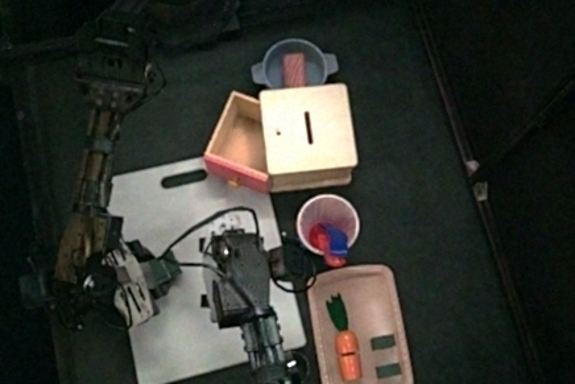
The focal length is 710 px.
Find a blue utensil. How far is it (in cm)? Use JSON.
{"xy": [335, 244], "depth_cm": 109.3}
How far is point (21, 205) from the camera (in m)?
1.96
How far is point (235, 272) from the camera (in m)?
0.85
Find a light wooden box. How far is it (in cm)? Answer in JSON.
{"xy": [298, 116], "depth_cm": 118.8}
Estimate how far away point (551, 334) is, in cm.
114.4
